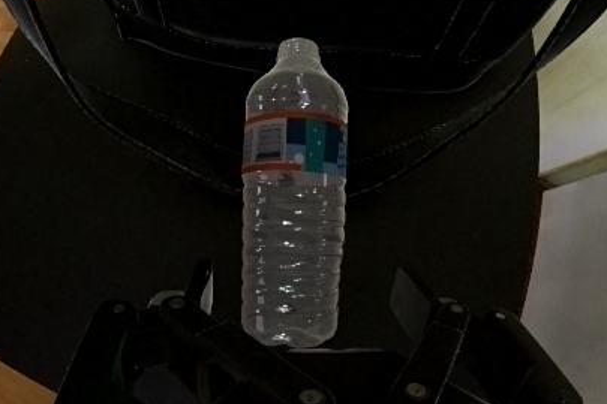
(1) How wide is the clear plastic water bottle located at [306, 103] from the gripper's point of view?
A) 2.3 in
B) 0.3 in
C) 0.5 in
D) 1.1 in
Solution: A
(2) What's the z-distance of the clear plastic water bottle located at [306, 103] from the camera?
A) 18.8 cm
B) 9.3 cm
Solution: A
